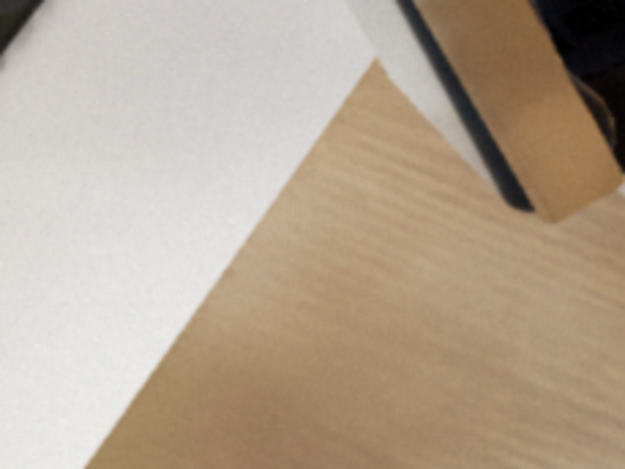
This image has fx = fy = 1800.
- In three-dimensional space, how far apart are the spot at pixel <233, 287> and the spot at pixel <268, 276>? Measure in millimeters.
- 7 mm.
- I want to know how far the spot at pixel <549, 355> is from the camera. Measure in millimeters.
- 288 mm.
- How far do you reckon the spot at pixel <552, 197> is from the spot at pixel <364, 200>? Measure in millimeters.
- 132 mm.
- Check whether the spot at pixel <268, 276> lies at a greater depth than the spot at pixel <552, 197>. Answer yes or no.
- Yes.
